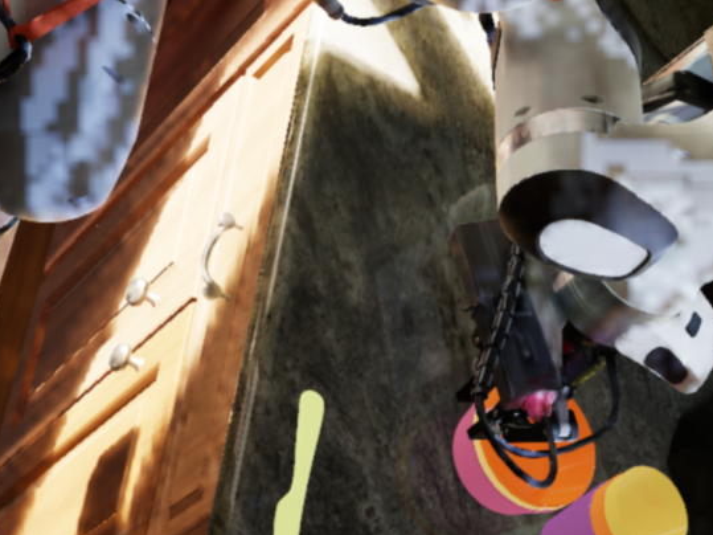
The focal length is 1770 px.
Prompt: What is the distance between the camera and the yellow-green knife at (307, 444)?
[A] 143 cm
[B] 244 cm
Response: [A] 143 cm

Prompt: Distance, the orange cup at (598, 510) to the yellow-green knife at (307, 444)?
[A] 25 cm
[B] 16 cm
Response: [A] 25 cm

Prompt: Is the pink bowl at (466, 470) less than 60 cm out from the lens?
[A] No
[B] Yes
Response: [A] No

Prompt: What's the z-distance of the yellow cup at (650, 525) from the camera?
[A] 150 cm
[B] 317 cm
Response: [A] 150 cm

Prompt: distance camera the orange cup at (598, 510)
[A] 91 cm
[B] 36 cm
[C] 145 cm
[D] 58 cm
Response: [C] 145 cm

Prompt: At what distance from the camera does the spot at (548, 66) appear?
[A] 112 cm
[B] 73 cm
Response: [A] 112 cm

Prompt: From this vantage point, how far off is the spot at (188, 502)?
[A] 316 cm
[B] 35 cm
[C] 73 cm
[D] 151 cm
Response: [D] 151 cm

